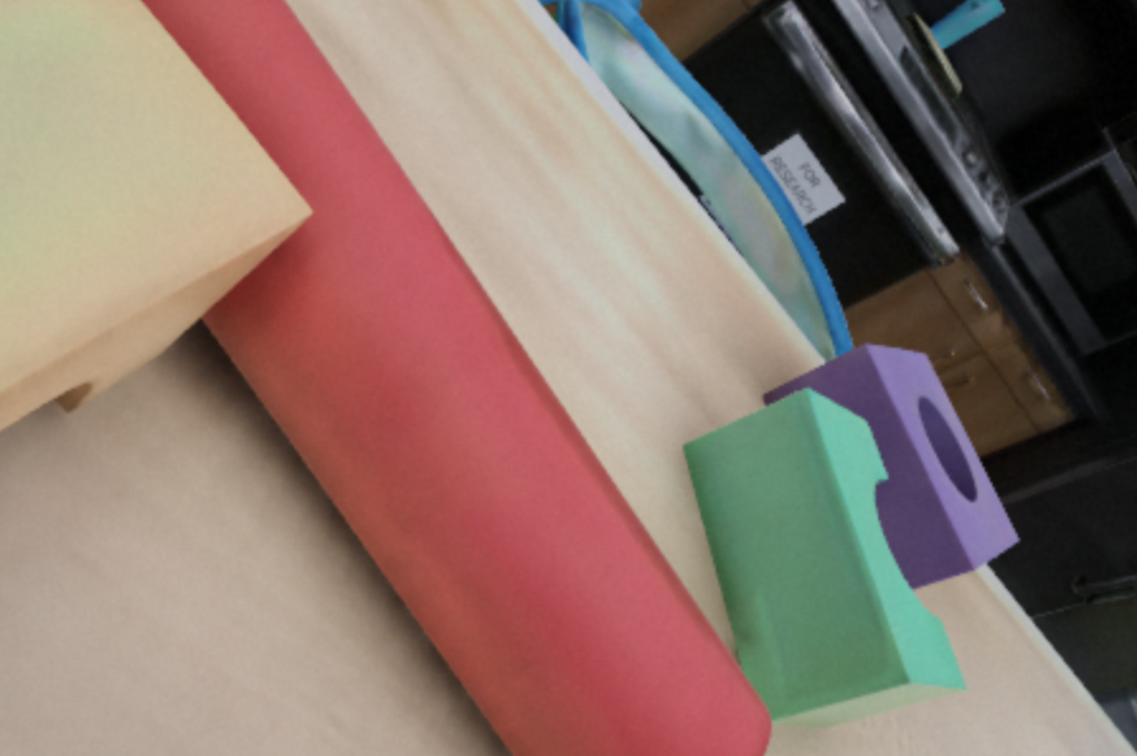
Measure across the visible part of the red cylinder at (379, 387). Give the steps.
Actual size: about 3.7 cm
Opposite edges: (294, 446), (497, 307)
Apparent size = sqrt((497 - 294)^2 + (446 - 307)^2) = 246 px
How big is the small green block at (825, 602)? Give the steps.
Actual size: about 8.0 cm
Opposite edges: (754, 411), (869, 717)
Apparent size = sqrt((869 - 754)^2 + (717 - 411)^2) = 327 px
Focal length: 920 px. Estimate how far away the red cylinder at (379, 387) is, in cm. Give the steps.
Depth = focal length * actual size / apparent size = 920 * 3.7 / 246 = 13.8 cm
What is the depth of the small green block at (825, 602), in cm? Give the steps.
Depth = focal length * actual size / apparent size = 920 * 8.0 / 327 = 22.5 cm
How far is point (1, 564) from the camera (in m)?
0.11
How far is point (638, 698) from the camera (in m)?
0.13
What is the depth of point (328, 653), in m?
0.14
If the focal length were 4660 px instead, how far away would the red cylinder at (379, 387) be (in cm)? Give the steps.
Depth = focal length * actual size / apparent size = 4660 * 3.7 / 246 = 70.1 cm
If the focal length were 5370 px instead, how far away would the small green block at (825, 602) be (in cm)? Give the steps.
Depth = focal length * actual size / apparent size = 5370 * 8.0 / 327 = 131.4 cm
